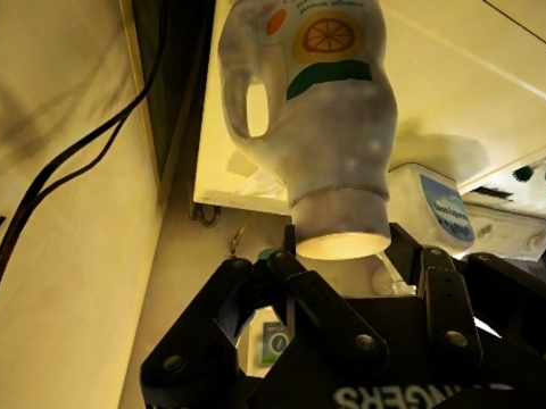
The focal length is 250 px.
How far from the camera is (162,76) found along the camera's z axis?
0.573 m

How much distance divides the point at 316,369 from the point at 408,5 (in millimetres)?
352

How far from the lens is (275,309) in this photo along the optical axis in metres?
0.115

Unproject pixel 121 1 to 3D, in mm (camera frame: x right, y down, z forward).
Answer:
(-173, -238, 319)

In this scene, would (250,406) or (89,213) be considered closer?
(250,406)

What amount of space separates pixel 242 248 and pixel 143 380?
3.087 feet

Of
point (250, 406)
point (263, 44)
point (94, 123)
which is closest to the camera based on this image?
point (250, 406)

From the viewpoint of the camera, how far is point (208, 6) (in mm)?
1188

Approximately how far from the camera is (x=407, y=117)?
0.408 meters

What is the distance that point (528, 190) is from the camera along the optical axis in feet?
2.603

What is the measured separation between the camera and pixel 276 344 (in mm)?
725

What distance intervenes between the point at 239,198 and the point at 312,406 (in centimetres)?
66.9

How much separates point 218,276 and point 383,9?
12.90 inches

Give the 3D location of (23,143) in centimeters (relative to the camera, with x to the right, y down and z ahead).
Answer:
(-18.0, -4.5, 20.8)

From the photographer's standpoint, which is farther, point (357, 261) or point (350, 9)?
point (357, 261)

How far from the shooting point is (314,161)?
150 mm

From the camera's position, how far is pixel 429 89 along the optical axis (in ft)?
1.164

